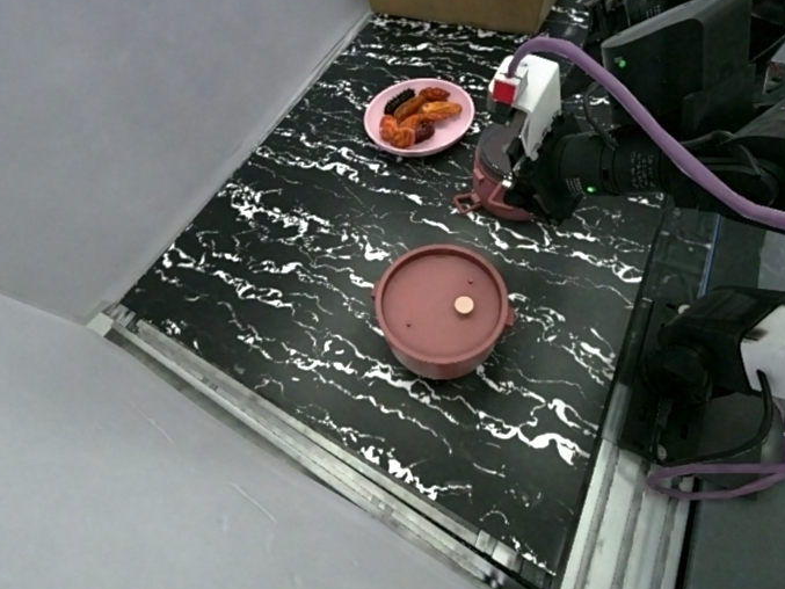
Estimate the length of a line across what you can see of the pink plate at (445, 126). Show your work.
Actual size ≈ 19.8 cm
Edges: (364, 117), (472, 117)
Size in pixels = 472 - 364 = 108 px
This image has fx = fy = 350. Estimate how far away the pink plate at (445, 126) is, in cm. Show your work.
Depth = focal length × actual size / size in pixels = 350 × 19.8 / 108 = 64.2 cm
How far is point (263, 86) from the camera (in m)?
0.699
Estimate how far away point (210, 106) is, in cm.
60.7
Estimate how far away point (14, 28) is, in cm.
38.0
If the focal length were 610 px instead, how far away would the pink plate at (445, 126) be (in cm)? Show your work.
Depth = focal length × actual size / size in pixels = 610 × 19.8 / 108 = 111.8 cm
